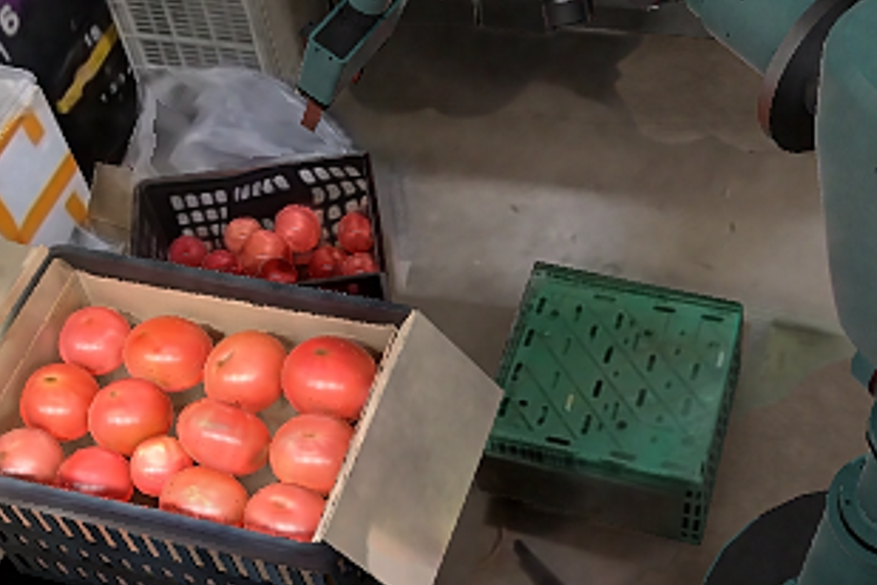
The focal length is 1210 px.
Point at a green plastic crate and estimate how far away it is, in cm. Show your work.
Location: (628, 373)
Endpoints: (585, 516), (637, 281)
Span in the image = √((637 - 585)² + (516 - 281)²) = 241 px
Real span ≈ 44.3 cm
Depth = focal length · real span / span in the image = 1210 · 44.3 / 241 = 222.4 cm
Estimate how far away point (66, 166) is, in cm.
245.8
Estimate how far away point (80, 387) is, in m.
1.40
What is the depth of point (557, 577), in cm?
210.6
